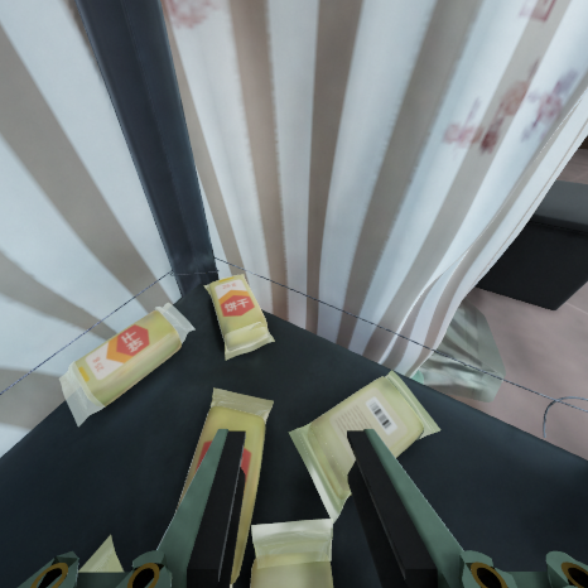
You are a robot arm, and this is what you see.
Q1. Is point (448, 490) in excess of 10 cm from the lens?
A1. Yes

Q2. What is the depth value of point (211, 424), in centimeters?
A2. 16.2 cm

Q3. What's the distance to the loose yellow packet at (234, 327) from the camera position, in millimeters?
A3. 206 mm

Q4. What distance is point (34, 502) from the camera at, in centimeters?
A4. 15.2 cm

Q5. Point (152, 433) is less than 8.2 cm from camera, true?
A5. No

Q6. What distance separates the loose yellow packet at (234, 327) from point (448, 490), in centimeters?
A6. 16.6 cm

